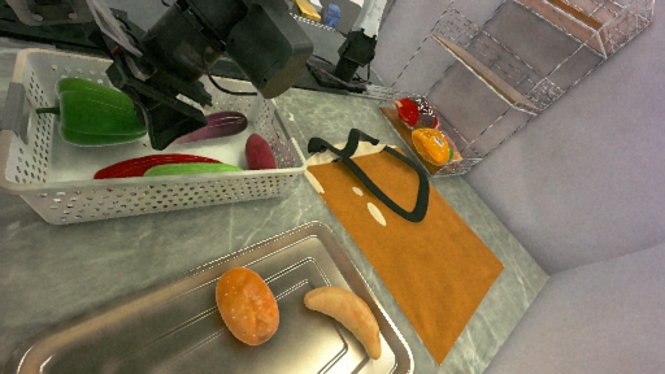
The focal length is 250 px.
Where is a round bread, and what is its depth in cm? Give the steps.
Pixel: (261, 317)
Endpoints: (229, 270), (265, 341)
Size in the image = sqrt((265 - 229)^2 + (341 - 270)^2) = 80 px
Real size ≈ 8.5 cm
Distance = focal length * real size / size in the image = 250 * 8.5 / 80 = 26.6 cm
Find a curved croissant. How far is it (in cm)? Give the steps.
Pixel: (339, 301)
Endpoints: (316, 288), (380, 340)
Size in the image = sqrt((380 - 316)^2 + (340 - 288)^2) = 82 px
Real size ≈ 10.3 cm
Distance = focal length * real size / size in the image = 250 * 10.3 / 82 = 31.4 cm
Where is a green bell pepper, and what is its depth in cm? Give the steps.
Pixel: (98, 107)
Endpoints: (82, 146), (103, 84)
Size in the image = sqrt((103 - 82)^2 + (146 - 84)^2) = 65 px
Real size ≈ 8.1 cm
Distance = focal length * real size / size in the image = 250 * 8.1 / 65 = 31.2 cm
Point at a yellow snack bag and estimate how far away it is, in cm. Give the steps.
Pixel: (431, 140)
Endpoints: (425, 128), (445, 164)
Size in the image = sqrt((445 - 425)^2 + (164 - 128)^2) = 41 px
Real size ≈ 11.2 cm
Distance = focal length * real size / size in the image = 250 * 11.2 / 41 = 68.3 cm
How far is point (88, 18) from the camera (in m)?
0.20
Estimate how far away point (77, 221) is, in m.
0.27
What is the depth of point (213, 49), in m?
0.26
